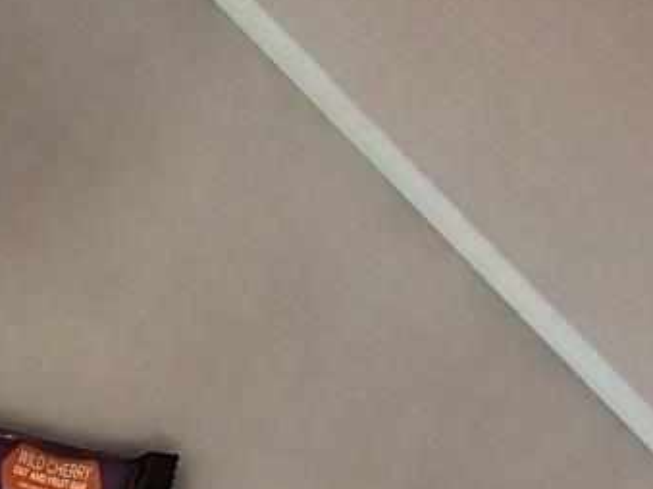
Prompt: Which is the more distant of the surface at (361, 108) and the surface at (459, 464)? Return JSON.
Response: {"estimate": "surface at (459, 464)"}

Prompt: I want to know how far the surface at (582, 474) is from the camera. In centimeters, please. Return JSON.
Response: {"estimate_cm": 200}

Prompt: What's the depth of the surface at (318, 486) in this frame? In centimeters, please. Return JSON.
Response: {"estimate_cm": 198}

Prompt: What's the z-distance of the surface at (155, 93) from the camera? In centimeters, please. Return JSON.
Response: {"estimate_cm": 203}

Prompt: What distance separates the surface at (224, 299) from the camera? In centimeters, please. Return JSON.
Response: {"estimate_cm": 200}

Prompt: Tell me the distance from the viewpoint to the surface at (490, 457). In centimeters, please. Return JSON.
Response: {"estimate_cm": 200}

